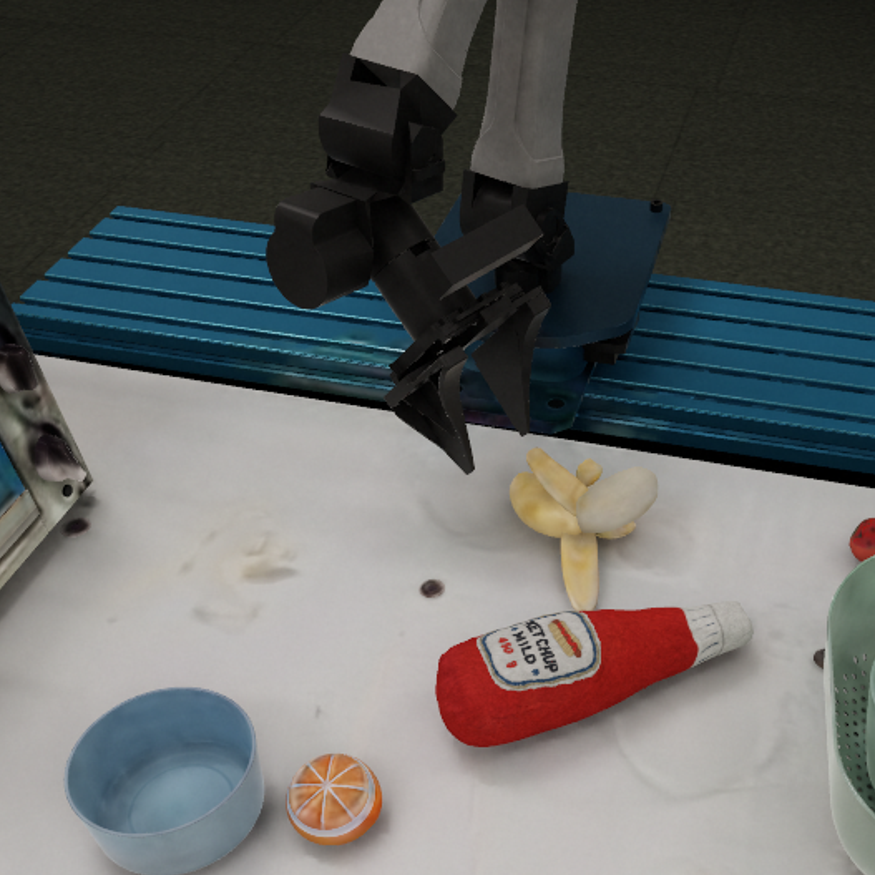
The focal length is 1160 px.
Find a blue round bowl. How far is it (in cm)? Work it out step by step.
Location: (173, 764)
Opposite edges: (117, 704), (227, 854)
Size in the image = sqrt((227 - 117)**2 + (854 - 704)**2) = 186 px
Actual size ~ 12.1 cm
Distance = focal length * actual size / size in the image = 1160 * 12.1 / 186 = 75.5 cm
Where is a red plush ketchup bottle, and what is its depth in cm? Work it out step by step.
Location: (603, 658)
Opposite edges: (438, 707), (743, 609)
Size in the image = sqrt((743 - 438)**2 + (707 - 609)**2) = 320 px
Actual size ~ 22.9 cm
Distance = focal length * actual size / size in the image = 1160 * 22.9 / 320 = 83.0 cm
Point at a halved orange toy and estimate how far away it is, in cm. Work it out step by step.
Location: (339, 791)
Opposite edges: (285, 799), (381, 799)
Size in the image = 381 - 285 = 96 px
Actual size ~ 5.9 cm
Distance = focal length * actual size / size in the image = 1160 * 5.9 / 96 = 71.3 cm
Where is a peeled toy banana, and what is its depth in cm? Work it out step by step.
Location: (601, 503)
Opposite edges: (511, 483), (611, 539)
Size in the image = sqrt((611 - 511)**2 + (539 - 483)**2) = 115 px
Actual size ~ 9.3 cm
Distance = focal length * actual size / size in the image = 1160 * 9.3 / 115 = 93.8 cm
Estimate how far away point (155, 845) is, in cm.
67.9
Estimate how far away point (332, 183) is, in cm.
81.3
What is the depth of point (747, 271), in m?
2.343
